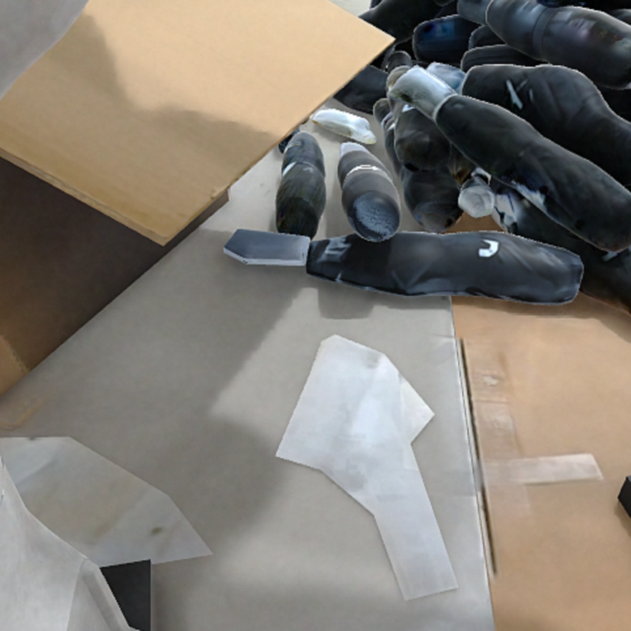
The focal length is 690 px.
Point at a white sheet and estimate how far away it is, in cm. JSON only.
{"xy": [341, 406], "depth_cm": 50.4}
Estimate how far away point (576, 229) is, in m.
0.583
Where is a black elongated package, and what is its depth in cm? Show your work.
Position in the image: (520, 258)
Endpoints: (223, 250), (583, 272)
Apparent span = √((583 − 223)² + (272 − 250)²) = 361 px
True span ≈ 32.3 cm
Distance from the camera = focal length × true span / apparent span = 690 × 32.3 / 361 = 61.7 cm
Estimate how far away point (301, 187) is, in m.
0.675
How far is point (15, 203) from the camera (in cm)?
46.5
